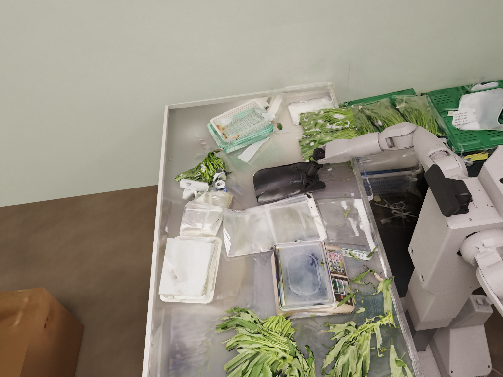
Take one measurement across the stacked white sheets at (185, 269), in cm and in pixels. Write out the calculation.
True size ≈ 23.7 cm
Edge pixels: (162, 266), (211, 273)
Apparent size = √((211 - 162)² + (273 - 266)²) = 49 px
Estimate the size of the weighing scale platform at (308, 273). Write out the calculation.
True size ≈ 24.8 cm
Edge pixels: (276, 277), (330, 272)
Apparent size = √((330 - 276)² + (277 - 272)²) = 54 px
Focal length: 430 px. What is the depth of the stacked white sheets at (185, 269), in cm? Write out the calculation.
Depth = focal length · true size / apparent size = 430 · 23.7 / 49 = 208.0 cm
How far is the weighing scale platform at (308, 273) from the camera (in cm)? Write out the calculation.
Depth = focal length · true size / apparent size = 430 · 24.8 / 54 = 197.5 cm
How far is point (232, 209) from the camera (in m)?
2.351
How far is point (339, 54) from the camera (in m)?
2.790
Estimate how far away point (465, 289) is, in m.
1.672
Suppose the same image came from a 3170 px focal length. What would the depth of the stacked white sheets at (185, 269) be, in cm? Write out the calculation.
Depth = focal length · true size / apparent size = 3170 · 23.7 / 49 = 1533.2 cm
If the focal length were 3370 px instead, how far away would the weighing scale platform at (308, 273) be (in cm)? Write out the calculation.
Depth = focal length · true size / apparent size = 3370 · 24.8 / 54 = 1547.7 cm
